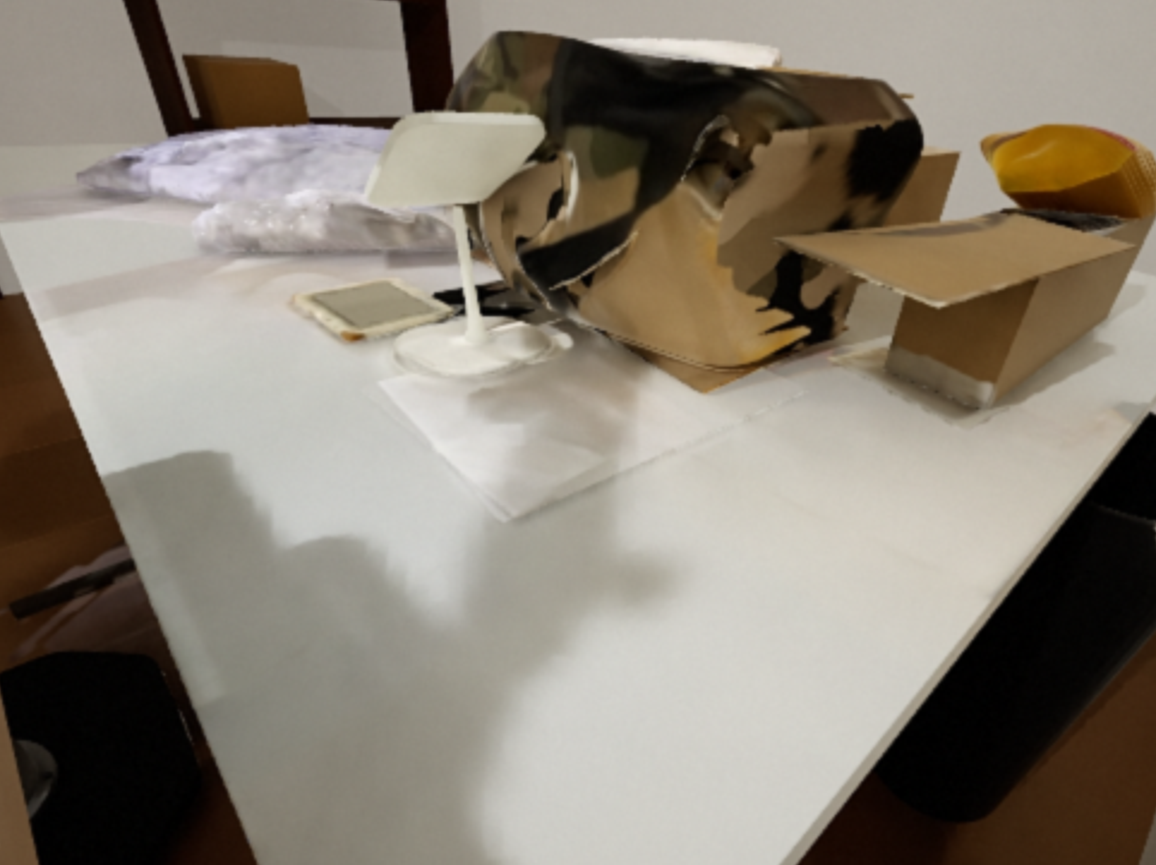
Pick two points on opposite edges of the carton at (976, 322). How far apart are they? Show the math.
Actual size ≈ 16.8 cm
Edge pixels: (964, 218), (987, 409)
Size in the image = √((987 - 964)² + (409 - 218)²) = 192 px
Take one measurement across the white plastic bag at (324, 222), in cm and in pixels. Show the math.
Actual size ≈ 6.7 cm
Edge pixels: (324, 189), (324, 249)
Size in the image = 249 - 189 = 60 px
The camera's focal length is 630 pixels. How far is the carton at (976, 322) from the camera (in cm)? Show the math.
Depth = focal length · actual size / size in the image = 630 · 16.8 / 192 = 55.1 cm
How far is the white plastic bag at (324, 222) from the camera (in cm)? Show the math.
Depth = focal length · actual size / size in the image = 630 · 6.7 / 60 = 70.3 cm
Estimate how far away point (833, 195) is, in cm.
48.3
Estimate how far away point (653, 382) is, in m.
0.537
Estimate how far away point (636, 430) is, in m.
0.469
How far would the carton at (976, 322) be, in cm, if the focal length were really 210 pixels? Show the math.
Depth = focal length · actual size / size in the image = 210 · 16.8 / 192 = 18.4 cm
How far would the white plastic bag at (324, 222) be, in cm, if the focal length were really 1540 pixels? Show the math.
Depth = focal length · actual size / size in the image = 1540 · 6.7 / 60 = 172.0 cm
